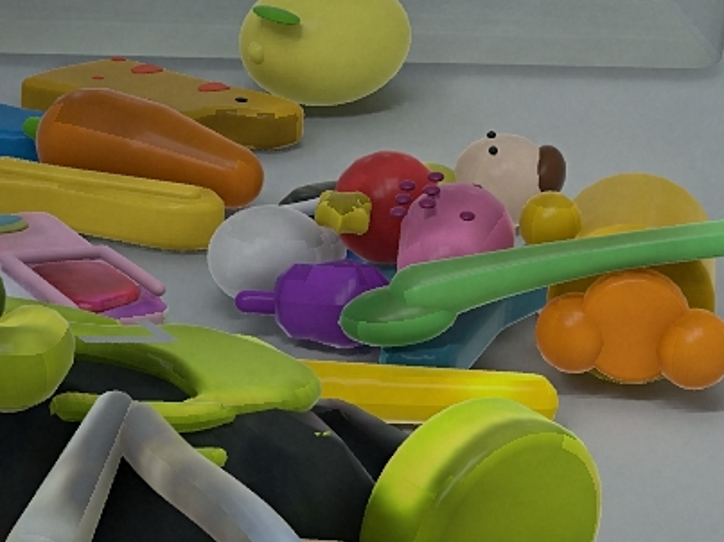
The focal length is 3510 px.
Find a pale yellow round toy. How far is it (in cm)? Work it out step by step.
Position in the image: (358, 26)
Opposite edges: (239, 39), (411, 39)
Span in pixels = 411 - 239 = 172 px
True span ≈ 5.4 cm
Distance from the camera = focal length · true span / span in pixels = 3510 · 5.4 / 172 = 110.2 cm
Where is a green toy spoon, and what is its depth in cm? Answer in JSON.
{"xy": [403, 307], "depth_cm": 85.0}
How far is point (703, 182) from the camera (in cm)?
103.9
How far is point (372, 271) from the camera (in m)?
0.879
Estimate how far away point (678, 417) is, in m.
0.858
